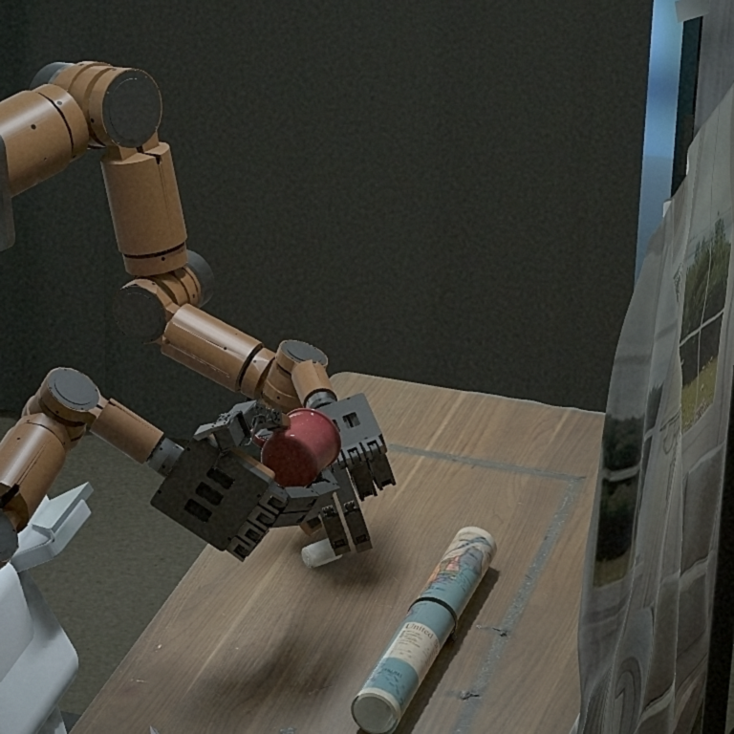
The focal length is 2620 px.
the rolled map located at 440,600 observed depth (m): 3.6
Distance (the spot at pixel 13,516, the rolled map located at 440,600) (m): 0.6
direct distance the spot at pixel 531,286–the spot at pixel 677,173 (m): 0.4
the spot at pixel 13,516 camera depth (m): 3.3
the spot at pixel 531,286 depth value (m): 5.4
